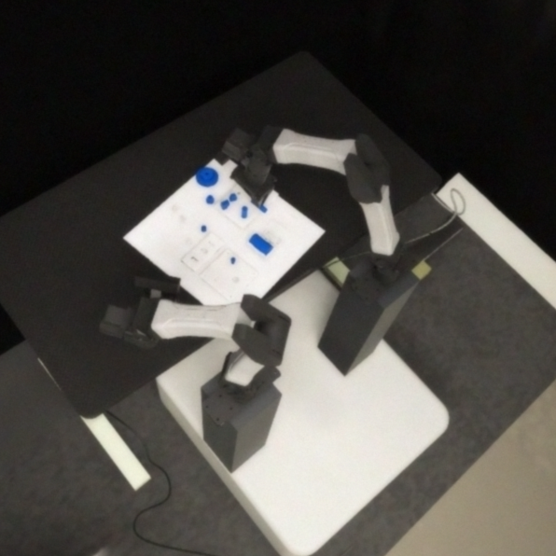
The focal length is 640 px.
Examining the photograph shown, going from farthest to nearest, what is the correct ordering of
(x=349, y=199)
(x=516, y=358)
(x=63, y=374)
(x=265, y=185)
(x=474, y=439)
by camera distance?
1. (x=516, y=358)
2. (x=474, y=439)
3. (x=349, y=199)
4. (x=265, y=185)
5. (x=63, y=374)

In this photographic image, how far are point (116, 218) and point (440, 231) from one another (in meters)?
1.616

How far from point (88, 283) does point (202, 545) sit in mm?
1108

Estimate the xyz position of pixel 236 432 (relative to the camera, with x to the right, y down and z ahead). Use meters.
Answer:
(-0.099, 0.367, 1.525)

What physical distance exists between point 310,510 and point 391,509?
48.4 cm

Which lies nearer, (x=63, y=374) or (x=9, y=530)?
(x=63, y=374)

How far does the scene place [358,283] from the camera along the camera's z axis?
1701 millimetres

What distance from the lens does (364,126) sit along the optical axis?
195.5 cm

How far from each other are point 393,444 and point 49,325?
3.800 feet

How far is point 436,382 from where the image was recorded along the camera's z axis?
257.0cm

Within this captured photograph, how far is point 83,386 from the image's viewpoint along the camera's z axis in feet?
4.982

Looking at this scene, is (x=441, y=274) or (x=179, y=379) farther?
(x=441, y=274)

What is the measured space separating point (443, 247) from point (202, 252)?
1.500 metres

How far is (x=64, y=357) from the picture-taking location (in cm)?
154.6

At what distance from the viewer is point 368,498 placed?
79.76 inches

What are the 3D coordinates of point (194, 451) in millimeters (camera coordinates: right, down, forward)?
(-308, 638, 2364)

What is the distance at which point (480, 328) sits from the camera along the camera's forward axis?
2.698 meters

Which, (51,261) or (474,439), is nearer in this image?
(51,261)

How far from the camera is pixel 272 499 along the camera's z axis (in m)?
1.992

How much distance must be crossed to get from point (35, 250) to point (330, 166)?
803 mm

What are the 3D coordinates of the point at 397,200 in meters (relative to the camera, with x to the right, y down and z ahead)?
(0.344, -0.224, 1.844)

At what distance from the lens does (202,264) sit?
1.678 metres

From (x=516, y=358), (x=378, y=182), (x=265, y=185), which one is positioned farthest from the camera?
(x=516, y=358)
